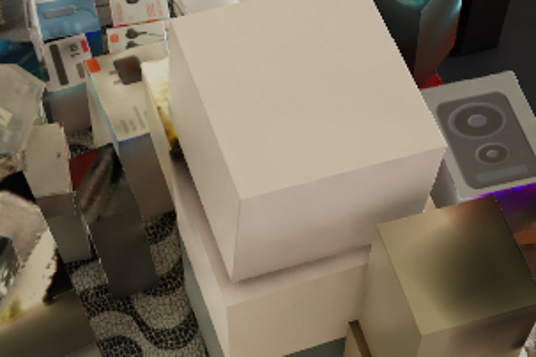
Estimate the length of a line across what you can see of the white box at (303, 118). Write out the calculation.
Physical size ≈ 22.6 cm
Edge pixels: (187, 162), (411, 78)
Apparent size = √((411 - 187)² + (162 - 78)²) = 239 px
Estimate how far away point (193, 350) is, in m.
1.449
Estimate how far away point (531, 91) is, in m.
2.394
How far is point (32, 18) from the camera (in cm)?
155.4
